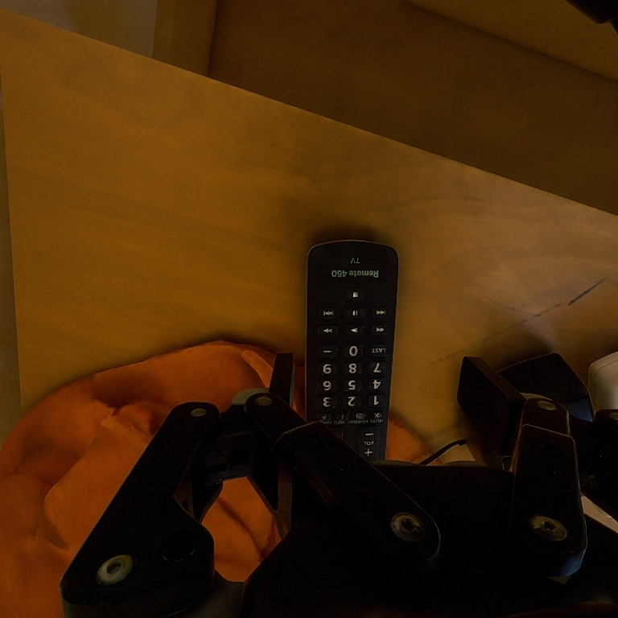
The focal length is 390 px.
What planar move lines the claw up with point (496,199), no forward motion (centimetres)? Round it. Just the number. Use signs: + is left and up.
[-7, 7]
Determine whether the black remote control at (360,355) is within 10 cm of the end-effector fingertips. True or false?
True
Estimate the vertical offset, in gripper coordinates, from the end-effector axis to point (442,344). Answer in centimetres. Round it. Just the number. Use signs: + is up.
-2
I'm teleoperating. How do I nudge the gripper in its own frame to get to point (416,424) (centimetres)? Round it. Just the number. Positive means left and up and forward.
[-5, -9, 9]
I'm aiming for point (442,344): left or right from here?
right
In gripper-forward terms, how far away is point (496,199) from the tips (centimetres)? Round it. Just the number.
6
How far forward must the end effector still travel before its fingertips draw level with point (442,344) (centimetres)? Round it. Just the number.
7
